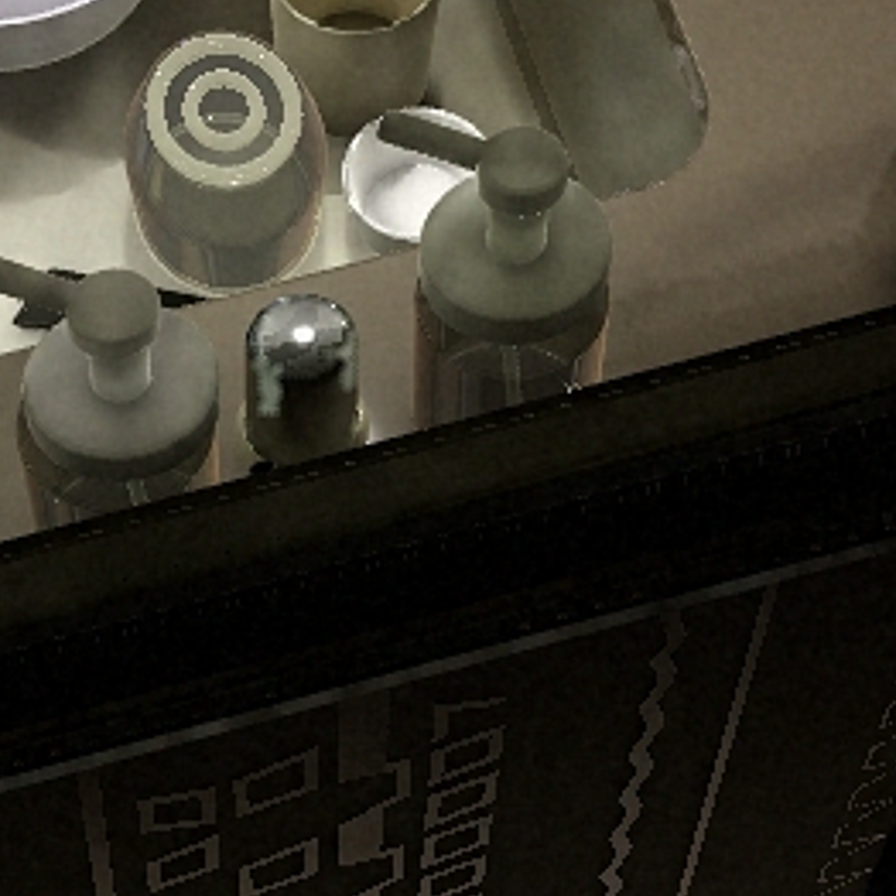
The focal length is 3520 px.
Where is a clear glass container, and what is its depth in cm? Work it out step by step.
Pixel: (261, 186)
Opposite edges: (128, 181), (324, 141)
Apparent size = √((324 − 128)² + (181 − 141)²) = 200 px
True size ≈ 8.3 cm
Distance from the camera = focal length × true size ÷ apparent size = 3520 × 8.3 ÷ 200 = 146.1 cm
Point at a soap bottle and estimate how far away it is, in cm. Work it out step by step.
Pixel: (473, 336)
Opposite edges: (417, 268), (611, 244)
Apparent size = √((611 − 417)² + (268 − 244)²) = 195 px
True size ≈ 6.2 cm
Distance from the camera = focal length × true size ÷ apparent size = 3520 × 6.2 ÷ 195 = 111.9 cm
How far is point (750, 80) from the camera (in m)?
1.271
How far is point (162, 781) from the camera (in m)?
1.241
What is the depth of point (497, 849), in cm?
141.0
